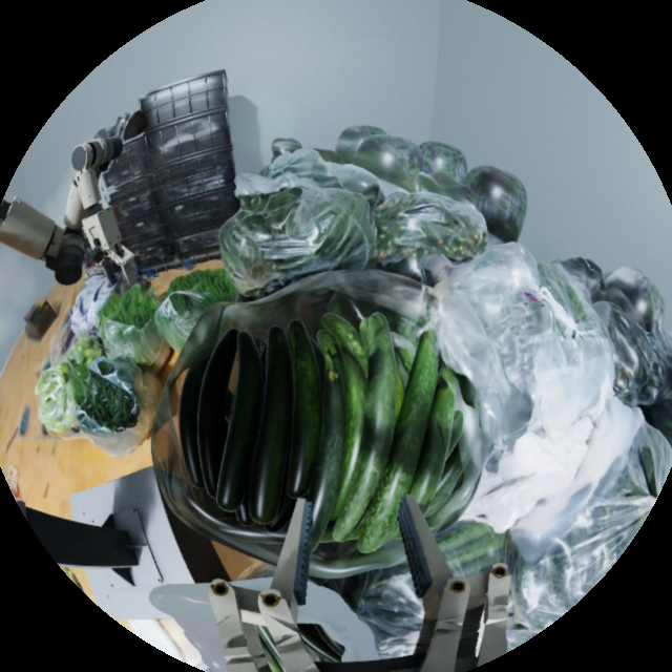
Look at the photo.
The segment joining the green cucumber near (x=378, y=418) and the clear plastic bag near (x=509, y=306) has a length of 28.2cm.
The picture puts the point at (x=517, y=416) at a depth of 26.1cm.
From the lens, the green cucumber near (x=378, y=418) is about 26.6cm away.
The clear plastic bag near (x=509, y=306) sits 33.3cm from the camera.
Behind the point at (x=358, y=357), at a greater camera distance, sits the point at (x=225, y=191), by 111.9cm.
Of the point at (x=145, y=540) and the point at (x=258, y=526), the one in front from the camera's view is the point at (x=258, y=526).
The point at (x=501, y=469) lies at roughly 29.0cm from the camera.
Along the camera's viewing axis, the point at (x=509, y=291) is 34.2cm out.
